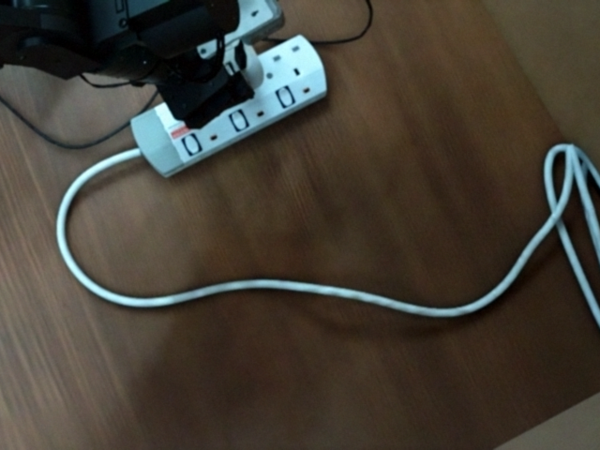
the white power cord @ (595, 309) distance to camera: 741 mm
viewer distance to pixel (544, 149): 789 mm
camera depth of pixel (583, 317): 754 mm
viewer distance to pixel (311, 12): 818 mm
pixel (396, 369) depth estimate: 742 mm
pixel (347, 447) distance to camera: 727 mm
